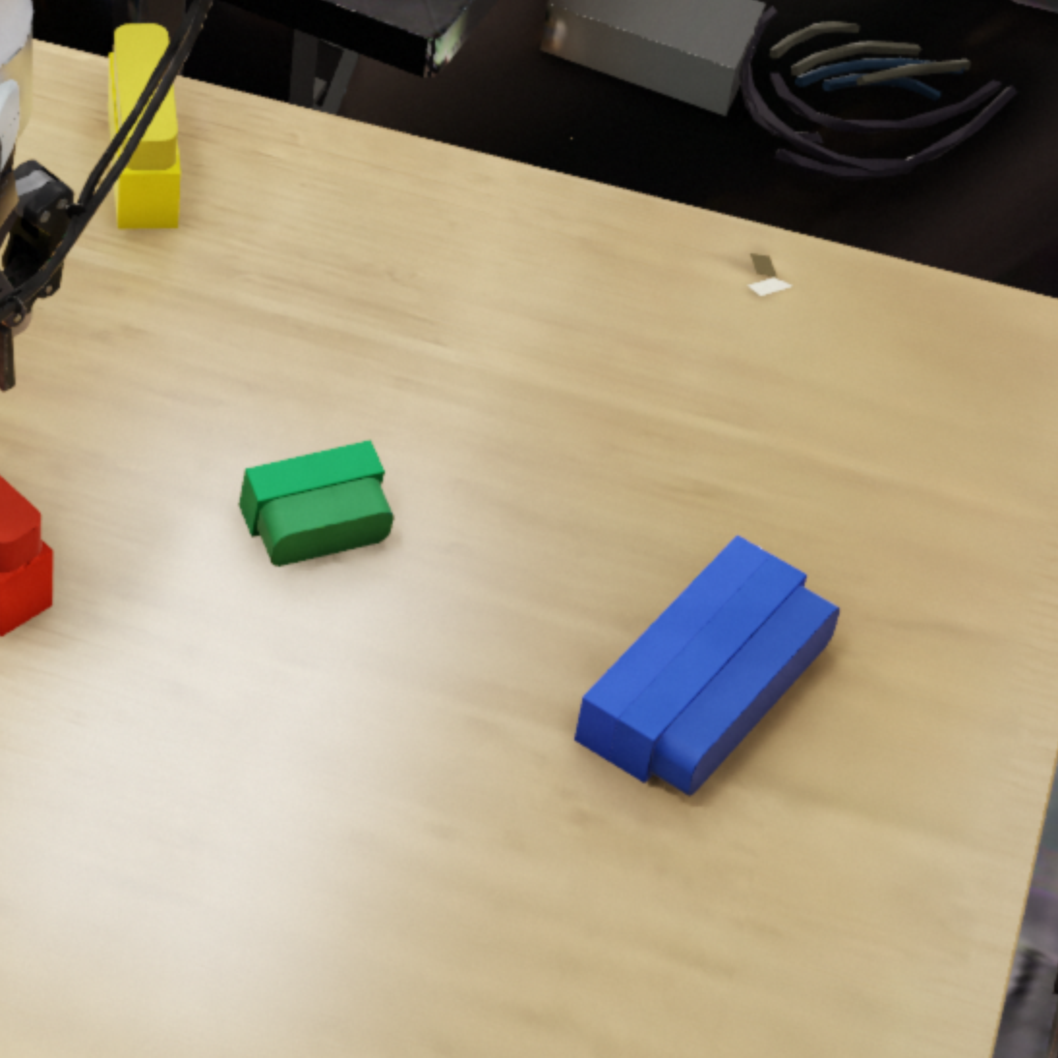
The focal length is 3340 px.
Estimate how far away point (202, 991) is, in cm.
139.9
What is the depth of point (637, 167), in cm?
292.9
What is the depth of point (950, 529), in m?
1.588
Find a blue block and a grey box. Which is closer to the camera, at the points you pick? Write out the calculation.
Blue block: at (683, 735), depth ≈ 146.0 cm
Grey box: at (654, 6), depth ≈ 299.2 cm
Depths: 146.0 < 299.2
Answer: blue block
